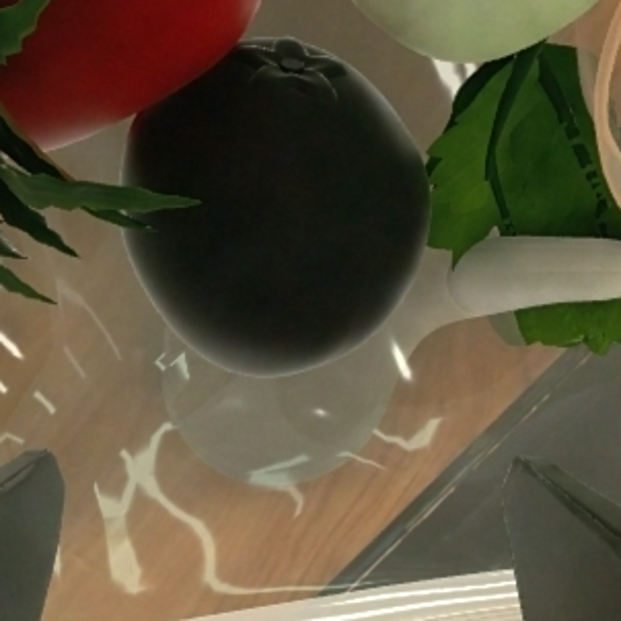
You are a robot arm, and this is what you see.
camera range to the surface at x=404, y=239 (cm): 15.0
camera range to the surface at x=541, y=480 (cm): 13.0
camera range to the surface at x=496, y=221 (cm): 18.2
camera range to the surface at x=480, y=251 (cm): 18.1
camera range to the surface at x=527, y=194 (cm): 17.9
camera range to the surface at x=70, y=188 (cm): 10.1
